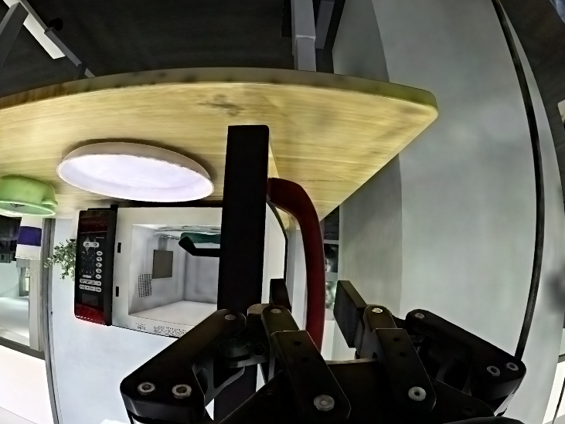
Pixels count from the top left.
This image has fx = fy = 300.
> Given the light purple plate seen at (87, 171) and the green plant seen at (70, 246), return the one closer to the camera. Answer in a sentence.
The light purple plate is the nearer one.
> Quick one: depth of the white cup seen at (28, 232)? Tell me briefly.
27.0 in from the camera.
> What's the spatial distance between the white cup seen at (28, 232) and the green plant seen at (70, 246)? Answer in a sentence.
I'd say 7.1 in.
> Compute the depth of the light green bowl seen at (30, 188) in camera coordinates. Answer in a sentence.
It's about 16.8 in away.
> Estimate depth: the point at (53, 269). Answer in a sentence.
That's 37.1 in.
